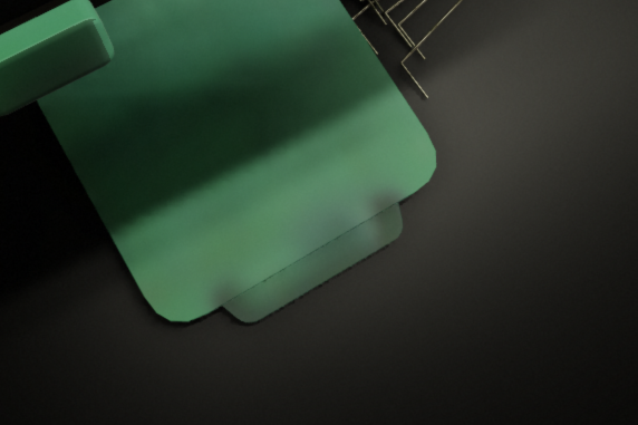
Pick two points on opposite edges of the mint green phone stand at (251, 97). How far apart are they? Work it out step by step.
Physical size ≈ 6.5 cm
Edge pixels: (92, 203), (357, 28)
Size in pixels = √((357 − 92)² + (203 − 28)²) = 318 px
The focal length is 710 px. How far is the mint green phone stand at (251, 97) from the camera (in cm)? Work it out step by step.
Distance = focal length × physical size ÷ size in pixels = 710 × 6.5 ÷ 318 = 14.5 cm
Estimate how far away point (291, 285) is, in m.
0.138
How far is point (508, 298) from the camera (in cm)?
14.0
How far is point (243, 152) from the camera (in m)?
0.142
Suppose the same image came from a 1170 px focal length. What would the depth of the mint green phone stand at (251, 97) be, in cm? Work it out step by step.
Distance = focal length × physical size ÷ size in pixels = 1170 × 6.5 ÷ 318 = 23.9 cm
